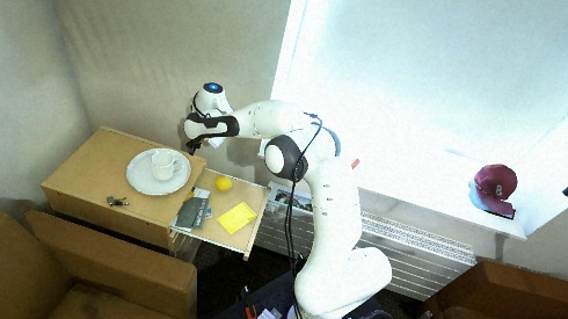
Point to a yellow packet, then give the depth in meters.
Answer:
[232, 223], 1.333 meters

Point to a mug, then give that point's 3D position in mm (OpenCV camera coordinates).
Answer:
[165, 168], at (-493, 35, 1286)

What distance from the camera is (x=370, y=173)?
1.598 metres

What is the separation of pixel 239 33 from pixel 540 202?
1490 millimetres

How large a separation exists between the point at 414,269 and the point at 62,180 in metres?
1.678

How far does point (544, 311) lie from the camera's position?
1521 mm

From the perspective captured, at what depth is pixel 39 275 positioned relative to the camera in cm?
111.3

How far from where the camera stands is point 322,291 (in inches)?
28.34

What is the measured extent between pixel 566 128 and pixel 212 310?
1.904 meters

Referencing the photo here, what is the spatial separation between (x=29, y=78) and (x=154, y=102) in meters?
0.484

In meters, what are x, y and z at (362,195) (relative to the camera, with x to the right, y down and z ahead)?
(0.366, 0.169, 1.575)

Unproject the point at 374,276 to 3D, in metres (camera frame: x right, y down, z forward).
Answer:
(0.207, 0.272, 0.774)

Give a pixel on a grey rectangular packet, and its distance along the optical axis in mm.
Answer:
[197, 205], 1347 mm

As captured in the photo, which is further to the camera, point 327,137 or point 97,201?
point 97,201

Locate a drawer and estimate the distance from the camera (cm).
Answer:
[239, 191], 145.4 cm

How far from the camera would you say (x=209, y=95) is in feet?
3.396

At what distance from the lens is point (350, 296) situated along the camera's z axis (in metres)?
0.745

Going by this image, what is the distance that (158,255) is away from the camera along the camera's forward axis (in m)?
1.173

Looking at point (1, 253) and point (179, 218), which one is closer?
point (1, 253)

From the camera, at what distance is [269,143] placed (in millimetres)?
754

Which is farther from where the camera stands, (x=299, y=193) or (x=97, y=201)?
(x=299, y=193)
